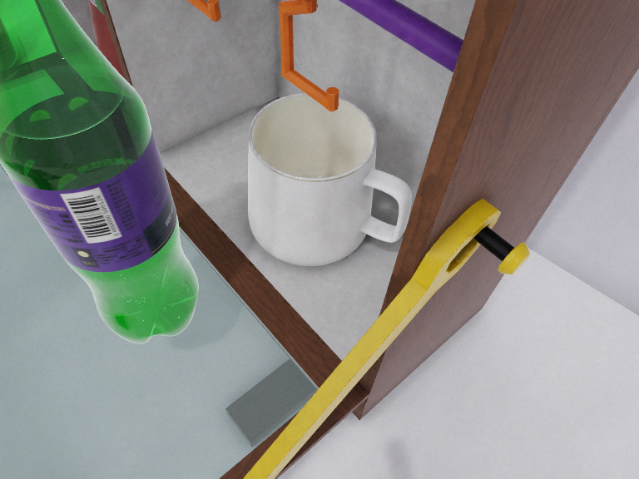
<question>I want to know how far the spot at <487, 261> is from the camera.</question>
<answer>287 millimeters</answer>
<question>Out of the green soda bottle @ <67, 184> and the white mug @ <331, 199>, which one is the farther away?</question>
<answer>the white mug</answer>
<question>How far is the hook @ <329, 101> from me, looking through this camera?</question>
<answer>235 millimeters</answer>
<question>How much distance separates the camera from the spot at <465, 27>?</question>
<answer>278 millimeters</answer>
